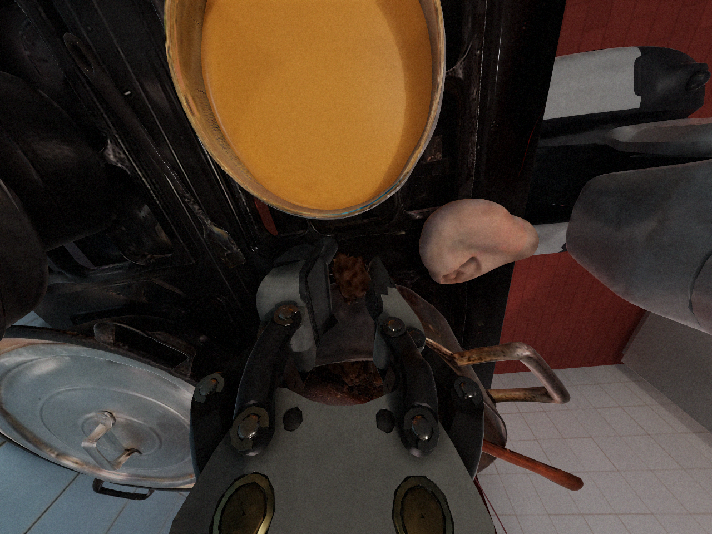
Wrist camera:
Which is the more distant of the wooden spoon located at (x=572, y=483) and the point at (x=381, y=406)?
Answer:
the wooden spoon located at (x=572, y=483)
I want the depth gap: how far behind the point at (x=550, y=395) is the point at (x=123, y=397) in millimeters?
Answer:
108 millimeters
Please identify which of the point at (x=610, y=99) and the point at (x=208, y=80) is nearest the camera.
Answer:
the point at (x=208, y=80)
Distance, the wooden spoon located at (x=572, y=483) to the point at (x=610, y=99) in millimeters?
Answer:
898 millimeters
Quick one: depth of the point at (x=426, y=79) in millimeters?
Answer:
171 millimeters
